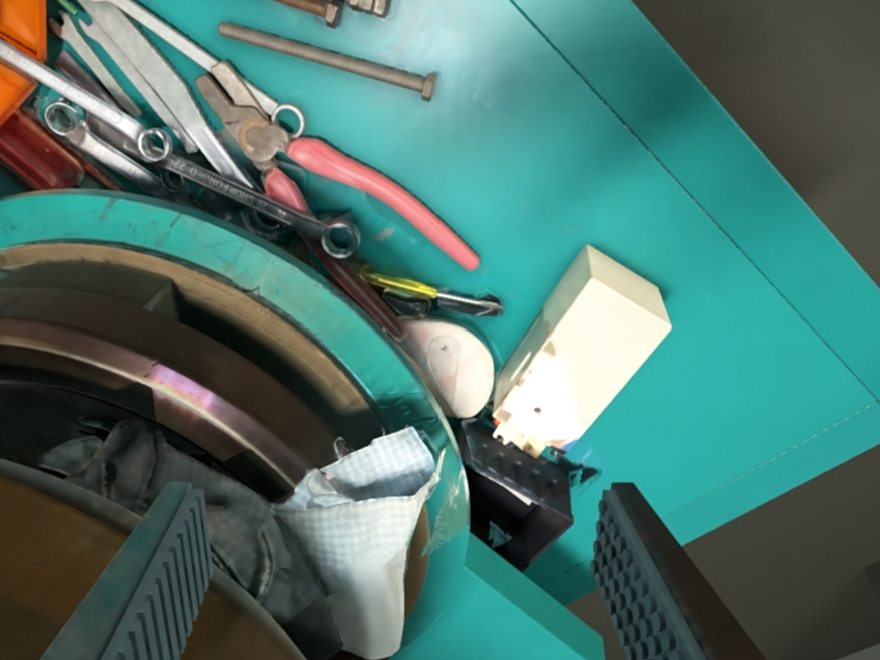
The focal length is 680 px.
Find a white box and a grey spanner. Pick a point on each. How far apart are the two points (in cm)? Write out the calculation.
White box: at (554, 377), depth: about 48.5 cm
Grey spanner: at (86, 54), depth: about 47.7 cm
Difference in the image plane: about 40.3 cm
Depth difference = 48.5 - 47.7 = 0.8 cm
Distance = sqrt(difference in the image plane^2 + depth difference^2) = sqrt(40.3^2 + 0.8^2) = 40.3 cm
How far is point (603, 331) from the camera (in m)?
0.460
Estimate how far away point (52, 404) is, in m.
0.375
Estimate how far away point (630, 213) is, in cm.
47.6
